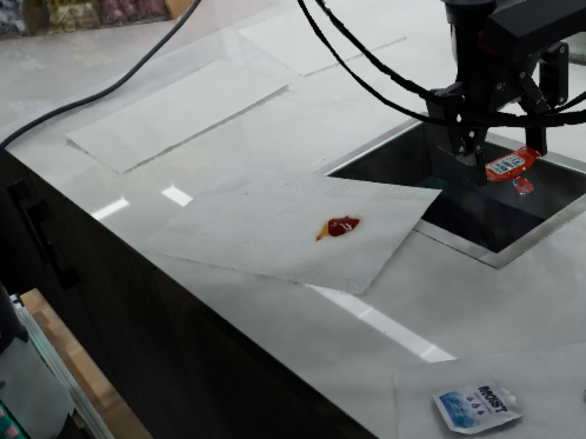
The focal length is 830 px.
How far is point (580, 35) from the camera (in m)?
1.017
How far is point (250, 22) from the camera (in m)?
1.463
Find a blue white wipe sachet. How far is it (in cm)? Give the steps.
Location: (483, 411)
Edges: (443, 417), (510, 393)
Apparent size = √((510 − 443)² + (417 − 393)²) = 71 px
Physical size ≈ 5.2 cm
Distance from the camera = focal length × physical size / apparent size = 830 × 5.2 / 71 = 60.8 cm
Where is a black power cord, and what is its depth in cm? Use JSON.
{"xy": [137, 68], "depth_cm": 132.6}
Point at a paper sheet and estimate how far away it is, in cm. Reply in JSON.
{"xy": [315, 215], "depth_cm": 87.1}
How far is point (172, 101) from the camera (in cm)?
122.4
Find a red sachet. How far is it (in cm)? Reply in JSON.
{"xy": [513, 165], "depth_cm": 77.7}
